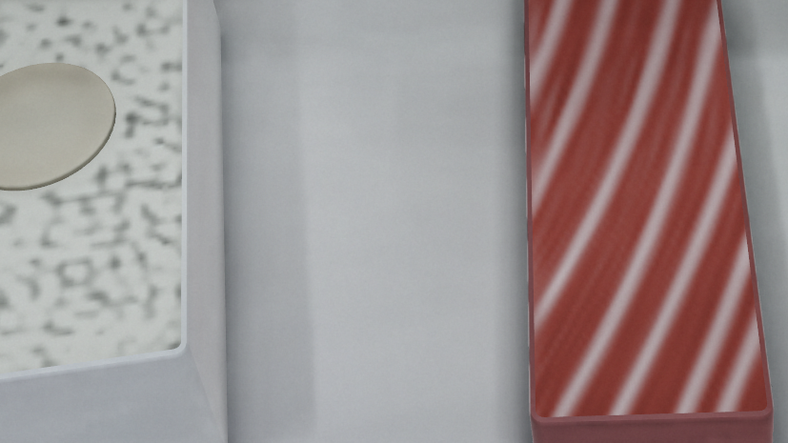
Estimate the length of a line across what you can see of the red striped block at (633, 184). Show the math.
Actual span ≈ 2.5 cm
Edges: (526, 186), (744, 183)
Apparent span = sqrt((744 - 526)^2 + (186 - 183)^2) = 218 px
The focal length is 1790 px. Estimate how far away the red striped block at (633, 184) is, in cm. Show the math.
Distance = focal length * actual span / apparent span = 1790 * 2.5 / 218 = 20.5 cm
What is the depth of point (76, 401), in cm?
18.7
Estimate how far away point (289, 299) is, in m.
0.21
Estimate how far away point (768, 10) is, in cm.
23.7
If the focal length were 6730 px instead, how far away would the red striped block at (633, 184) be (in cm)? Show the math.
Distance = focal length * actual span / apparent span = 6730 * 2.5 / 218 = 77.2 cm
